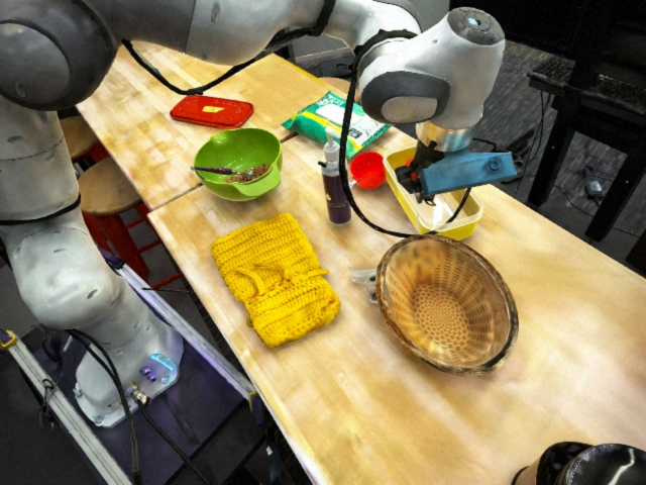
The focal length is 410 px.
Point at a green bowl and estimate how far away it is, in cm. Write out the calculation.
Pixel: (246, 150)
Edges: (193, 164), (282, 164)
Size in the image = 282 - 193 = 89 px
Real size ≈ 19.0 cm
Depth = focal length × real size / size in the image = 410 × 19.0 / 89 = 87.5 cm
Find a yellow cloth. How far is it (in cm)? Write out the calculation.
Pixel: (254, 256)
Edges: (238, 300), (317, 257)
Size in the image = √((317 - 238)² + (300 - 257)²) = 90 px
Real size ≈ 15.8 cm
Depth = focal length × real size / size in the image = 410 × 15.8 / 90 = 72.0 cm
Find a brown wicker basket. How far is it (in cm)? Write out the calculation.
Pixel: (468, 340)
Edges: (390, 247), (505, 362)
Size in the image = √((505 - 390)² + (362 - 247)²) = 163 px
Real size ≈ 22.8 cm
Depth = focal length × real size / size in the image = 410 × 22.8 / 163 = 57.3 cm
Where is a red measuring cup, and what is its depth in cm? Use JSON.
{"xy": [364, 166], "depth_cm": 90.6}
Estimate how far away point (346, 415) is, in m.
0.58
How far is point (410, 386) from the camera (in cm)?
59.7
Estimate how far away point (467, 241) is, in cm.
75.4
